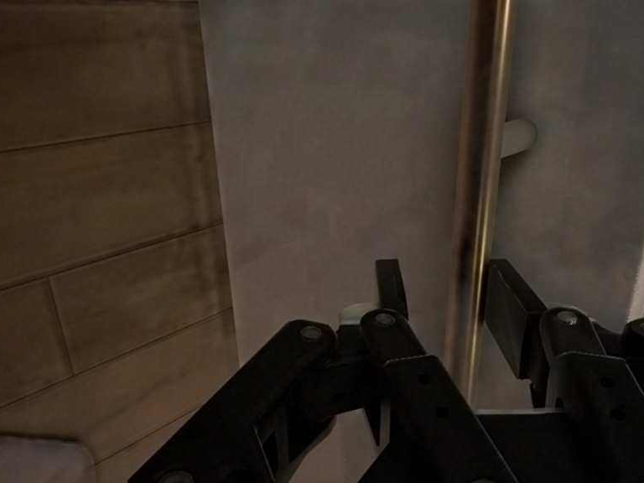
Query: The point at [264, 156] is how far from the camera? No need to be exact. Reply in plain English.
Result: The camera sees the point at [264, 156] at a depth of 0.27 metres.
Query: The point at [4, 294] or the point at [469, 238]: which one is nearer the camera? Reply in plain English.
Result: Between the point at [469, 238] and the point at [4, 294], the nearer to the camera turns out to be the point at [469, 238].
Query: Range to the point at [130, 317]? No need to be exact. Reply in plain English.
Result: The camera sees the point at [130, 317] at a depth of 0.95 metres.
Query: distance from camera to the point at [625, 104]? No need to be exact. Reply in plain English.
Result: The point at [625, 104] is at a depth of 0.14 metres.
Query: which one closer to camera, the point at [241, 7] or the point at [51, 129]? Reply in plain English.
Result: Looking at the point at [241, 7] and the point at [51, 129], the camera sits closer to the point at [241, 7].
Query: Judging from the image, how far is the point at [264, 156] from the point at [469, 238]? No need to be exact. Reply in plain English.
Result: The direct distance between the point at [264, 156] and the point at [469, 238] works out to 0.15 metres.
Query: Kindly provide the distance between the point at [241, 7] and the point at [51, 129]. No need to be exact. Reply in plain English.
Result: The real-world distance between the point at [241, 7] and the point at [51, 129] is approximately 0.64 metres.
